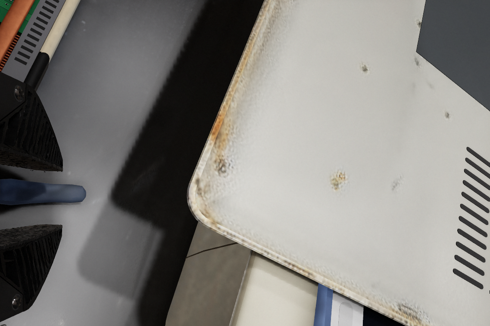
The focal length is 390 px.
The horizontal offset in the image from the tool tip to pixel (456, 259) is 7.6 inches to the right.
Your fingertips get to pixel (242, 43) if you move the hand 3.6 inches to the right, 4.8 inches up and 5.0 inches forward.
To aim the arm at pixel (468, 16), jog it 9.0 inches to the right and 4.3 inches up.
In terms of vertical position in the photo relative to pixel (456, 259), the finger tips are further up.
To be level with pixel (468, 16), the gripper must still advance 2.5 inches.
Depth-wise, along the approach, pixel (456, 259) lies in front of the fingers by 0.3 inches.
